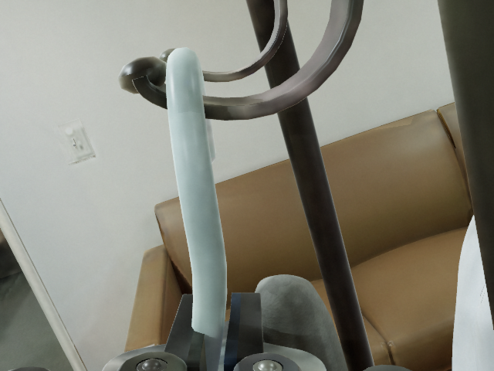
Which vertical way does the arm shift, in its camera's picture, to aim straight at the clothes rack at (280, 80)? up
How far must the end effector move forward until its tips are level with the clothes rack at (280, 80)? 5.7 in
Which way is the clothes rack at (280, 80) from the fingertips, left or right, and how far? right: 1.0 in
